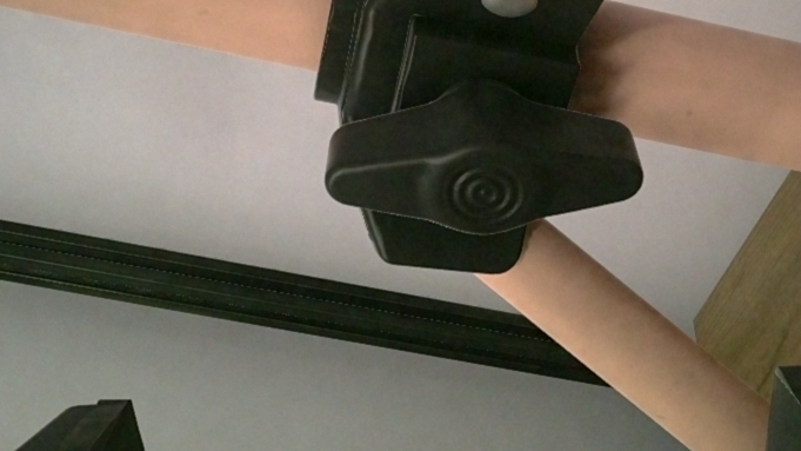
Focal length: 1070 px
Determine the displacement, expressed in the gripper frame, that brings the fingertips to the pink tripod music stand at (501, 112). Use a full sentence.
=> To touch the pink tripod music stand, the robot must shift its gripper 6 millimetres right, 13 millimetres up and 37 millimetres forward.
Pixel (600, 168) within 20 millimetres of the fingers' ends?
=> no
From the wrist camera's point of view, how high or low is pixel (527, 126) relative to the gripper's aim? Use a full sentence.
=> On the wrist cam picture, pixel (527, 126) is away from where the fingers aim, vertically, by 12 millimetres up.
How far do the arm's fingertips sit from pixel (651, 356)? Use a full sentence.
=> The straight-line distance between the gripper tips and pixel (651, 356) is 60 millimetres.
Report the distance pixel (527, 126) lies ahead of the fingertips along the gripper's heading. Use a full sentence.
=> The remaining forward travel before the fingers are even with pixel (527, 126) is 36 millimetres.
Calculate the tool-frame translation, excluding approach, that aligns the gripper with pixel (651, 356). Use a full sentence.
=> Aligning the claw with pixel (651, 356) in the end effector's frame takes 28 millimetres right and 30 millimetres down.
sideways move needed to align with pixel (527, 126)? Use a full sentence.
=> Measured sideways from the fingers, the position of pixel (527, 126) is 9 millimetres right.
